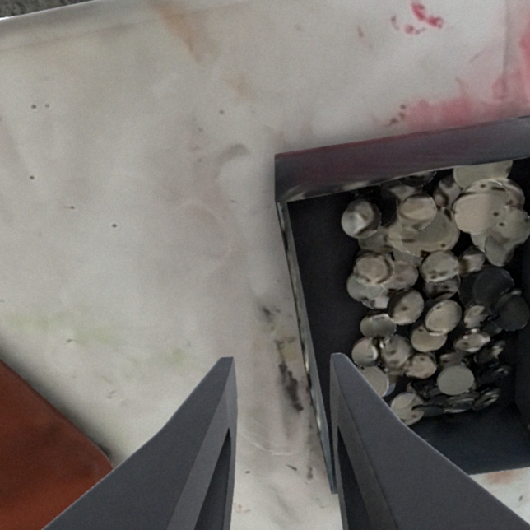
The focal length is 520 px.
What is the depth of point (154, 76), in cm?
15.3
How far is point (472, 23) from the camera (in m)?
0.150
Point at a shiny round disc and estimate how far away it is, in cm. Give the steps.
Location: (370, 266)
Opposite edges: (353, 269), (394, 269)
Size in the image = 394 - 353 = 41 px
True size: about 1.4 cm
Depth = focal length * true size / size in the image = 520 * 1.4 / 41 = 17.8 cm
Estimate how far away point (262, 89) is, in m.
0.156
